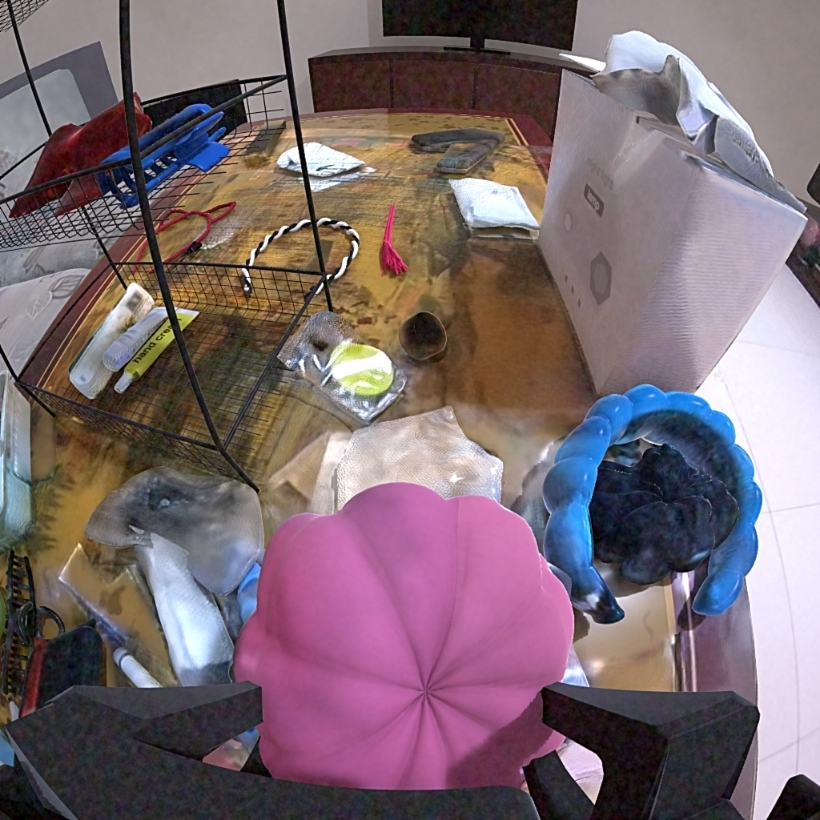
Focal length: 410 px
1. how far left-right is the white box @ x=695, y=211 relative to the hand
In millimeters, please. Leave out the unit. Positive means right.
165
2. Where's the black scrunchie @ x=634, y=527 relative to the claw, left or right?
right
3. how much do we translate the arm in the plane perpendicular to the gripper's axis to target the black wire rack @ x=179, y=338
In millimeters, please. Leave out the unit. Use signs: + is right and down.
-107, -127
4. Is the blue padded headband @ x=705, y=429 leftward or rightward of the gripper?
right
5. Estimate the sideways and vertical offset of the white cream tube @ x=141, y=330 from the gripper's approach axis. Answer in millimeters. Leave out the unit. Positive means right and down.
-254, -187
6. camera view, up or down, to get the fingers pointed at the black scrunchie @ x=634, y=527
up
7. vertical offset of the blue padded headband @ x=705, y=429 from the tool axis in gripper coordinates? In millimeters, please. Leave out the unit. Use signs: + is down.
-88
